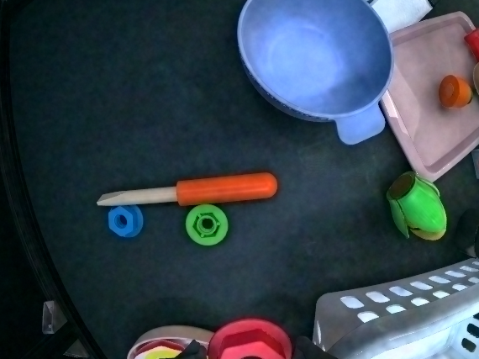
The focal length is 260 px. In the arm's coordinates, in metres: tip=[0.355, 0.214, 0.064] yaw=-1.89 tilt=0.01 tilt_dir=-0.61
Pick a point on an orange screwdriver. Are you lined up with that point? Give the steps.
Orange screwdriver: at (224, 188)
Where the gripper would land: (245, 248)
Gap right in the picture ≈ -0.016 m
Gap up in the picture ≈ 0.055 m
Picture right, in the arm's axes = (cos(yaw), sin(yaw)) = (cos(-1.89), sin(-1.89)) = (-0.314, -0.949)
Picture up, in the arm's axes = (-sin(yaw), cos(yaw)) = (0.949, -0.314)
Move = gap right × picture right + gap up × picture up = -0.016 × (-0.314, -0.949) + 0.055 × (0.949, -0.314) = (0.057, -0.002) m
New position = tip + move = (0.355, 0.214) + (0.057, -0.002) = (0.412, 0.212) m
Distance to move = √(0.057² + (-0.002)²) = 0.057 m
Lined up (within 0.02 m)? 0.057 ≥ 0.02, so no
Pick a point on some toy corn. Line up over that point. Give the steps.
Toy corn: at (423, 211)
Where the gripper would land: (245, 248)
Gap right in the picture ≈ 0.144 m
Gap up in the picture ≈ 0.036 m
Picture right, in the arm's axes = (cos(yaw), sin(yaw)) = (cos(-1.89), sin(-1.89)) = (-0.314, -0.949)
Picture up, in the arm's axes = (-sin(yaw), cos(yaw)) = (0.949, -0.314)
Move = gap right × picture right + gap up × picture up = 0.144 × (-0.314, -0.949) + 0.036 × (0.949, -0.314) = (-0.011, -0.148) m
New position = tip + move = (0.355, 0.214) + (-0.011, -0.148) = (0.344, 0.066) m
Distance to move = √((-0.011)² + (-0.148)²) = 0.148 m
Lined up already (within 0.02 m)? 0.148 ≥ 0.02, so no
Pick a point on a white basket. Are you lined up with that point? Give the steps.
White basket: at (397, 320)
Where the gripper would land: (245, 248)
Gap right in the picture ≈ 0.085 m
Gap up in the picture ≈ -0.016 m
Picture right, in the arm's axes = (cos(yaw), sin(yaw)) = (cos(-1.89), sin(-1.89)) = (-0.314, -0.949)
Picture up, in the arm's axes = (-sin(yaw), cos(yaw)) = (0.949, -0.314)
Move = gap right × picture right + gap up × picture up = 0.085 × (-0.314, -0.949) + (-0.016) × (0.949, -0.314) = (-0.042, -0.076) m
New position = tip + move = (0.355, 0.214) + (-0.042, -0.076) = (0.313, 0.138) m
Distance to move = √((-0.042)² + (-0.076)²) = 0.087 m
Lined up (within 0.02 m)? 0.087 ≥ 0.02, so no
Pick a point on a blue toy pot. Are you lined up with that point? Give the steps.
Blue toy pot: at (323, 34)
Where the gripper would land: (245, 248)
Gap right in the picture ≈ 0.072 m
Gap up in the picture ≈ 0.194 m
Picture right, in the arm's axes = (cos(yaw), sin(yaw)) = (cos(-1.89), sin(-1.89)) = (-0.314, -0.949)
Picture up, in the arm's axes = (-sin(yaw), cos(yaw)) = (0.949, -0.314)
Move = gap right × picture right + gap up × picture up = 0.072 × (-0.314, -0.949) + 0.194 × (0.949, -0.314) = (0.161, -0.129) m
New position = tip + move = (0.355, 0.214) + (0.161, -0.129) = (0.516, 0.085) m
Distance to move = √(0.161² + (-0.129)²) = 0.206 m
Lined up (within 0.02 m)? 0.206 ≥ 0.02, so no
